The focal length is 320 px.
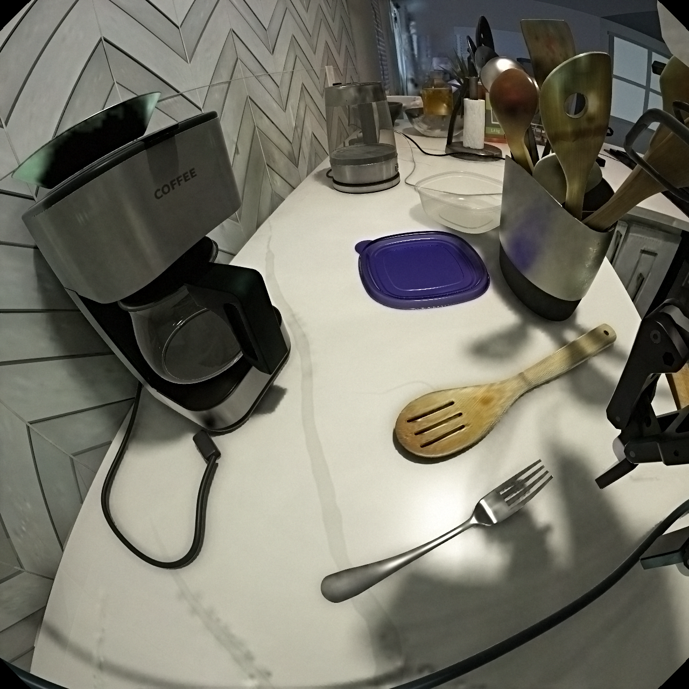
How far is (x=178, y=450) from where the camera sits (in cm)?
28.3

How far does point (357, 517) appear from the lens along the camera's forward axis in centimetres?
22.4

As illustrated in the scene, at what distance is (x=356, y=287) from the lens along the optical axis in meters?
0.411

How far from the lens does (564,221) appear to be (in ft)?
0.759

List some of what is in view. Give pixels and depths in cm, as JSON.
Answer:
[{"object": "silver fork", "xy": [340, 583], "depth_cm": 18.7}, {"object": "dark cable", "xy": [520, 639], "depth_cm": 10.1}, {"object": "steel utensil holder", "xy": [530, 239], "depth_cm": 28.6}, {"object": "glass kettle", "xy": [358, 137], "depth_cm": 53.9}, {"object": "purple lid", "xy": [451, 264], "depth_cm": 41.7}]

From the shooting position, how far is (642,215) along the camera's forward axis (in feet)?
1.752

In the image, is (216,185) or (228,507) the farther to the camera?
(228,507)

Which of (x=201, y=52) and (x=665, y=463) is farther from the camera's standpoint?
(x=201, y=52)

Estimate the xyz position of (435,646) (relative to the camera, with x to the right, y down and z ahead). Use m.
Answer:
(0.063, 0.209, 0.146)

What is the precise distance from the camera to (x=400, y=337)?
1.122 feet

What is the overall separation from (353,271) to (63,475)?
44.3 centimetres

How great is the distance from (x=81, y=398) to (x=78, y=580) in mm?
199

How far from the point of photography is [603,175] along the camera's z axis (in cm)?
66.4

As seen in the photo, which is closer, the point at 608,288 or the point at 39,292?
the point at 39,292

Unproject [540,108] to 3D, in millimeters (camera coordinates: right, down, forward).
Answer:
(132, -158, 145)

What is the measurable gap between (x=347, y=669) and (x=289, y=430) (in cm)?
21.3

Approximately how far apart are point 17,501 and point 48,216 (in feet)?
0.884

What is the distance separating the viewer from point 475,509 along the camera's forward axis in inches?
8.19
